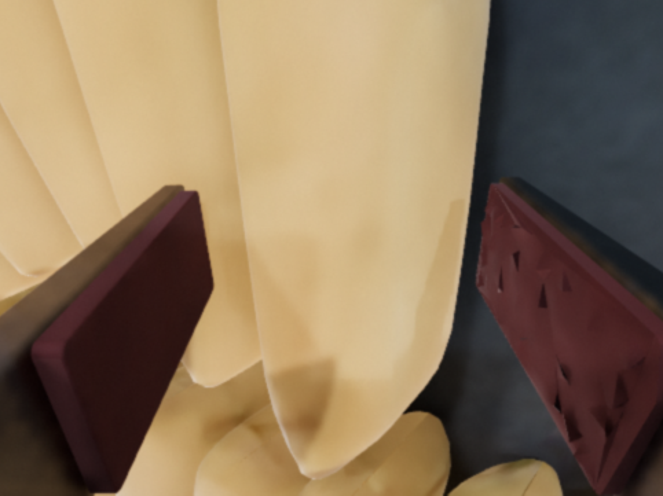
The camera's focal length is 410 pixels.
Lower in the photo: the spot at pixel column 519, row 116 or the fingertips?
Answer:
The fingertips
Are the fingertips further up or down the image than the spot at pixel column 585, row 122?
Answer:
Down
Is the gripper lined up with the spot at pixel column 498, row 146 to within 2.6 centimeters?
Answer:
No
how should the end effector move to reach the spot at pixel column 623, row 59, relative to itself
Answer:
6.0 centimeters to the right / 3.0 centimeters up / 2.6 centimeters forward
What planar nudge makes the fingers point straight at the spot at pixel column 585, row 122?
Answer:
5.6 centimeters to the right / 1.7 centimeters up
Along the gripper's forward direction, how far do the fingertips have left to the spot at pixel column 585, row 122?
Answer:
Around 2.7 centimeters
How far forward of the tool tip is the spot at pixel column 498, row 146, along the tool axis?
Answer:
Around 3.2 centimeters
